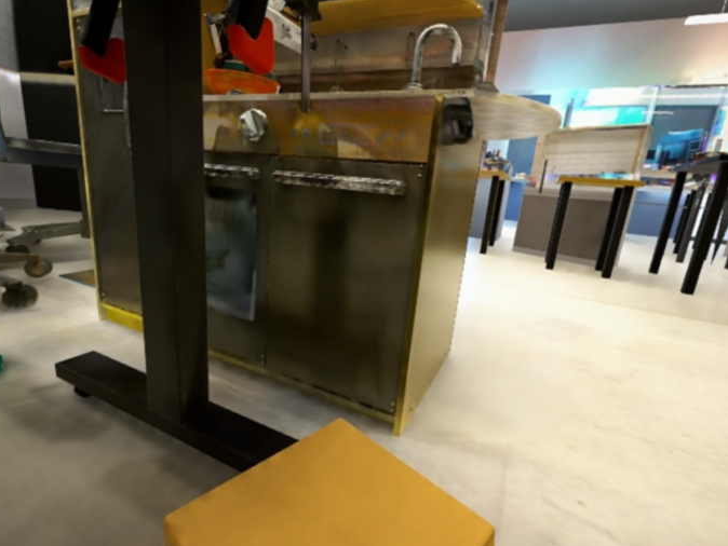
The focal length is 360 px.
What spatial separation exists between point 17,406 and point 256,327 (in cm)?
41.3

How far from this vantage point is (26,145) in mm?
1297

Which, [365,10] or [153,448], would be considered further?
[365,10]

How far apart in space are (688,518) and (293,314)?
0.695 meters

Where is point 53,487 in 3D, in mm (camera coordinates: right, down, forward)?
(-413, 286, 479)

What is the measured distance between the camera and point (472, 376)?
2.827 feet

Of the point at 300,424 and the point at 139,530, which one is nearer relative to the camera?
the point at 139,530

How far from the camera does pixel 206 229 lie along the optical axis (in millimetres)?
764

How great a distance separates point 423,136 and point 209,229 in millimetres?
492

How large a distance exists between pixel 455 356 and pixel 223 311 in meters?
0.601

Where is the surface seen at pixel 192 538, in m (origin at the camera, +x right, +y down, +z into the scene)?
(-0.117, 0.183, 0.245)

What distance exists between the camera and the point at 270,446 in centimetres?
49.5

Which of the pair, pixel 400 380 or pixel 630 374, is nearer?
pixel 400 380

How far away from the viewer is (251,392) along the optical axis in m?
0.724

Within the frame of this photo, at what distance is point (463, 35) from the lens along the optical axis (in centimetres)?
79.8

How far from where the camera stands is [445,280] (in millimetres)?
741

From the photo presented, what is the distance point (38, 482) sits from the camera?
19.06 inches
